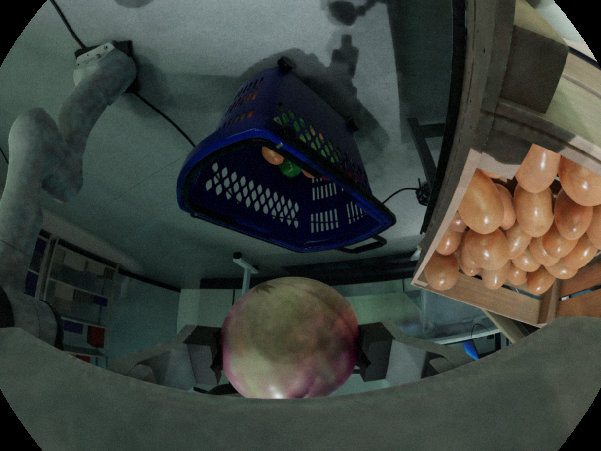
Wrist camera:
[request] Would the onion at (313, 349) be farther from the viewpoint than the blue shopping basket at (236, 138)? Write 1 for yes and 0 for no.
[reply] 0
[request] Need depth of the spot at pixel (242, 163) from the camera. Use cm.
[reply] 61.3 cm
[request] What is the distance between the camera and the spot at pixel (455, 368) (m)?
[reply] 0.037 m
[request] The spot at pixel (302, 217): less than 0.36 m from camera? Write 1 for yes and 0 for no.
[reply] 0
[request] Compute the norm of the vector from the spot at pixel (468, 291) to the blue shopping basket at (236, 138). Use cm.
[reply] 51.4 cm
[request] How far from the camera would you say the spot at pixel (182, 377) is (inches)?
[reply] 2.3 in
